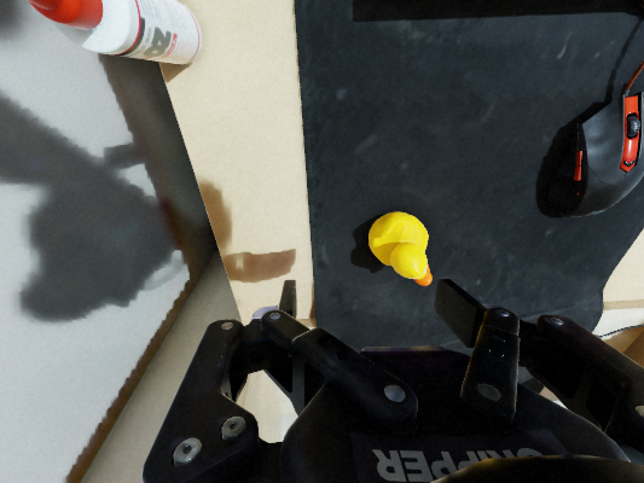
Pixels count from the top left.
Question: Relative to the camera, is the surface at 15,174 nearer than the surface at 498,181?
A: No
B: Yes
Answer: A

Question: Relative to the camera, is the yellow rubber duck at 390,245 nearer than the surface at 235,64?
A: Yes
B: No
Answer: B

Question: Relative to the camera, is the surface at 557,345 nearer than the surface at 288,187?
A: No
B: Yes
Answer: B

Question: Relative to the camera, is the surface at 620,138 nearer than the surface at 541,318?
A: Yes
B: No
Answer: B

Question: how far is it the surface at 557,345 to the yellow rubber duck at 390,245
A: 18.1 centimeters
B: 35.8 centimeters
Answer: A

